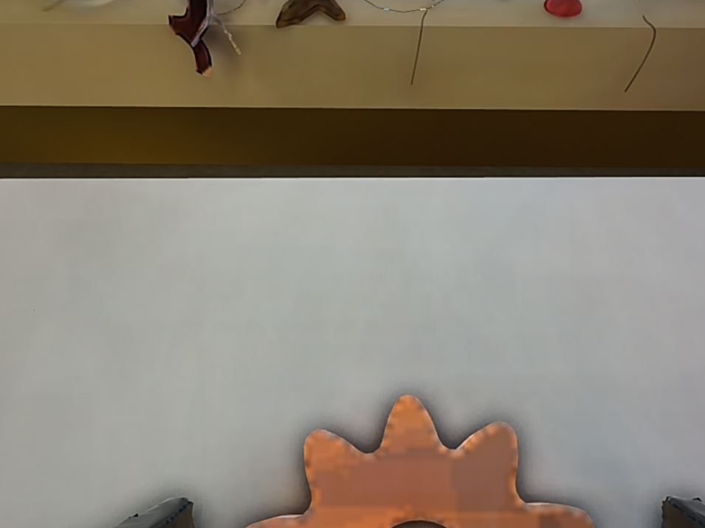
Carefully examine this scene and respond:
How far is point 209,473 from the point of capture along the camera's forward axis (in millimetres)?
80

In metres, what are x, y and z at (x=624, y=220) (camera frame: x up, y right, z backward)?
(0.011, 0.066, -0.098)

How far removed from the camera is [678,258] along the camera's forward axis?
9.2 centimetres

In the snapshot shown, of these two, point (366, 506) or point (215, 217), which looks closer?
point (366, 506)

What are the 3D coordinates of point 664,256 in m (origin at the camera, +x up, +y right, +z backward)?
(0.002, 0.072, -0.093)

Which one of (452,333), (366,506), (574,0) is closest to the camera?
(366,506)

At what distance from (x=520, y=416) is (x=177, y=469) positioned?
6.4cm

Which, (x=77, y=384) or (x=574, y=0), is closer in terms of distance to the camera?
(x=77, y=384)

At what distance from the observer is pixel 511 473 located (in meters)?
0.067

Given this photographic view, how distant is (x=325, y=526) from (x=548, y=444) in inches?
1.66

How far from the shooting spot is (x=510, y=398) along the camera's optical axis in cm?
8.2

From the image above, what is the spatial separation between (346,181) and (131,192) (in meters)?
0.054

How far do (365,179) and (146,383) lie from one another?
6.6 centimetres

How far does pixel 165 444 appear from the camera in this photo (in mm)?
83

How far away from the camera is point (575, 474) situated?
75 millimetres

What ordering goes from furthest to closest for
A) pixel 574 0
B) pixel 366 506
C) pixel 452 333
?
pixel 574 0 > pixel 452 333 > pixel 366 506

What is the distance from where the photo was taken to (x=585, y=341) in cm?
8.5

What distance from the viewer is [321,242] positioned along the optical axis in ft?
0.330

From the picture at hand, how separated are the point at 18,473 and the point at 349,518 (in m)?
0.061

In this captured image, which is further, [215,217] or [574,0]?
[574,0]

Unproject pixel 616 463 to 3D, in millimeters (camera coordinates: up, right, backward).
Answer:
(-36, 48, -75)

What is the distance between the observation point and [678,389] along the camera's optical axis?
0.080 m

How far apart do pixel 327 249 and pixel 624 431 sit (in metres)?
0.070
